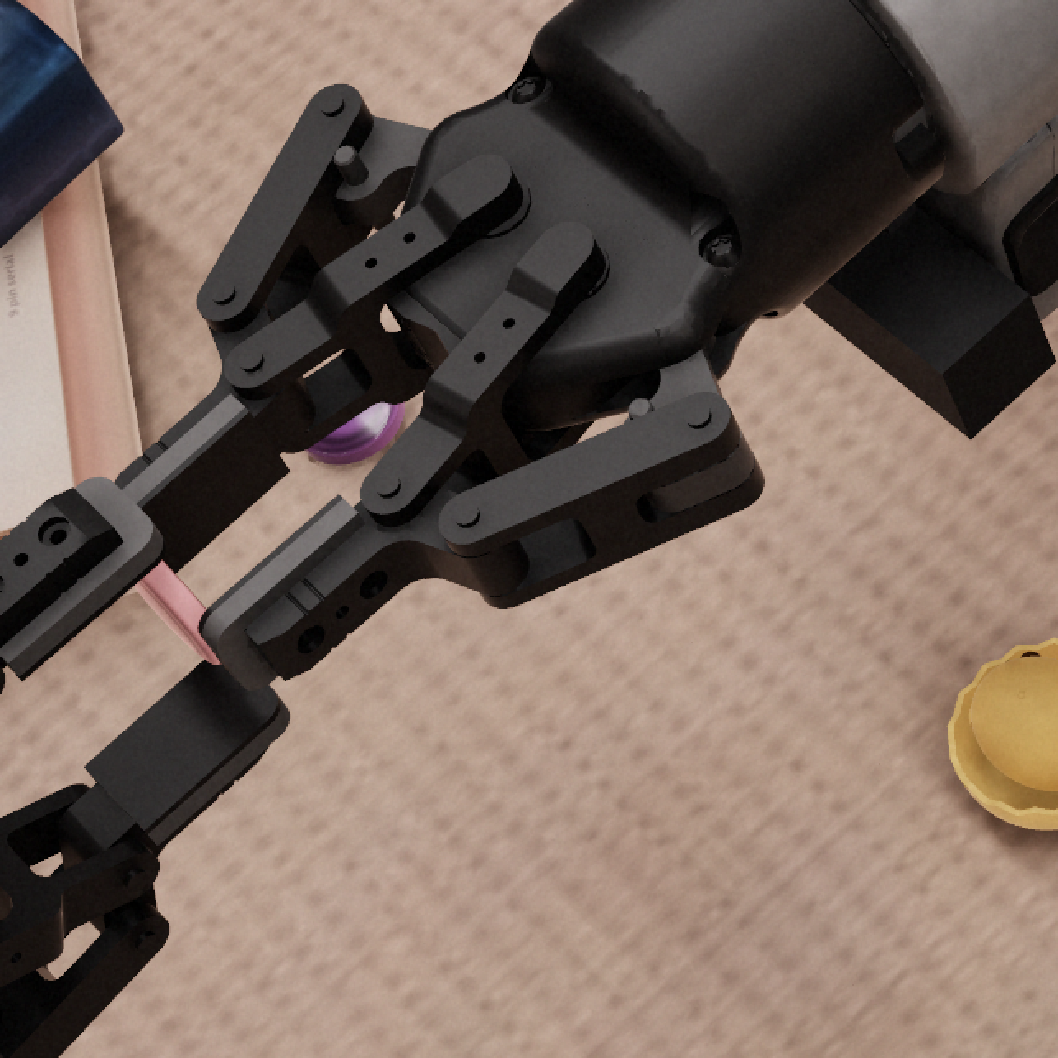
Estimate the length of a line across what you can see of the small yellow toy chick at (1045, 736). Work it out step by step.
Actual span ≈ 3.1 cm
Opposite edges: (1045, 656), (1045, 791)
Span in the image = 791 - 656 = 135 px
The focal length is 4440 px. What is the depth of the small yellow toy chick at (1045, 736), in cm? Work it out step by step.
Depth = focal length × actual span / span in the image = 4440 × 3.1 / 135 = 102.0 cm
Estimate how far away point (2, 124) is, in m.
1.141
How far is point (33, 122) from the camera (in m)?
1.147
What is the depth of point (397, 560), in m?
0.850
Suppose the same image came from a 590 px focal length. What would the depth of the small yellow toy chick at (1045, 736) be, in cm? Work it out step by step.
Depth = focal length × actual span / span in the image = 590 × 3.1 / 135 = 13.5 cm
